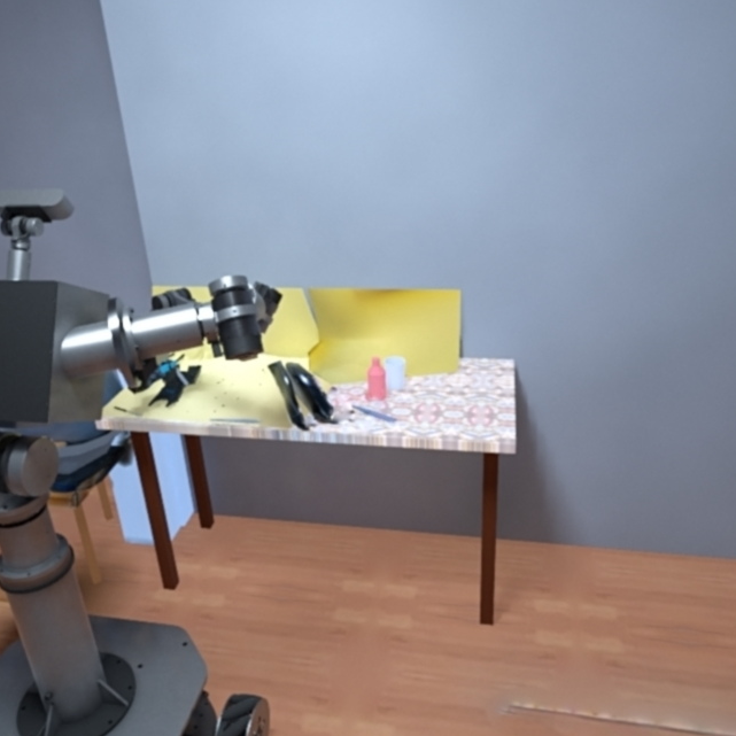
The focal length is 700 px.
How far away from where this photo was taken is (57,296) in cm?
119.1

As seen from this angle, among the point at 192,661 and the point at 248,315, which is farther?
the point at 192,661

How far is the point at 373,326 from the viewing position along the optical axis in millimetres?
2184

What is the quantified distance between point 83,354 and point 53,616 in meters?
0.551

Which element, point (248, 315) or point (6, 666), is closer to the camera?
point (248, 315)

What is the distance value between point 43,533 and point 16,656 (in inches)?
21.94

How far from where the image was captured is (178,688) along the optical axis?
1582mm

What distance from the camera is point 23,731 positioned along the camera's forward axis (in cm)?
148.6

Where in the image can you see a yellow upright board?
(347, 323)

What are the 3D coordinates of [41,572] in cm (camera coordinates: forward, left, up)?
(133.2, 62.0, -38.7)

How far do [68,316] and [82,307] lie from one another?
0.147 feet

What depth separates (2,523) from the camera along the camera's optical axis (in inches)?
50.76

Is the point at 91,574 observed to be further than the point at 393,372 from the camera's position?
Yes

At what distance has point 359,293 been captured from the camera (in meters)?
2.152

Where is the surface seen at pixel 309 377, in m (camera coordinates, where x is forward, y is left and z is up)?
(1.992, 0.168, -0.025)

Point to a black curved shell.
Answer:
(292, 385)

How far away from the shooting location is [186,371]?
2.110 metres

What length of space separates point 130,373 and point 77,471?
1.139 m

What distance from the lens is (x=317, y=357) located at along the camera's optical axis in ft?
7.220
